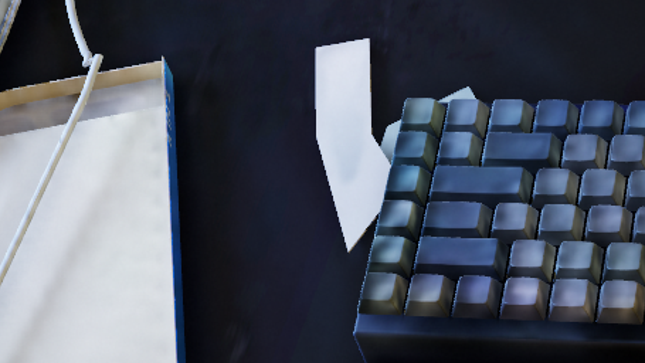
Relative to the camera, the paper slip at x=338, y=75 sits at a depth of 105 centimeters.
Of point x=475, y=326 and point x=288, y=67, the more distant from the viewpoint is point x=288, y=67.
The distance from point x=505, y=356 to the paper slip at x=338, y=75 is 18 centimeters.
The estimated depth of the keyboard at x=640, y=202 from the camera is 94 centimeters.
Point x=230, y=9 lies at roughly 109 centimeters from the camera.
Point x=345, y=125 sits 103 centimeters from the camera.
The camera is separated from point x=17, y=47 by 110 centimeters.
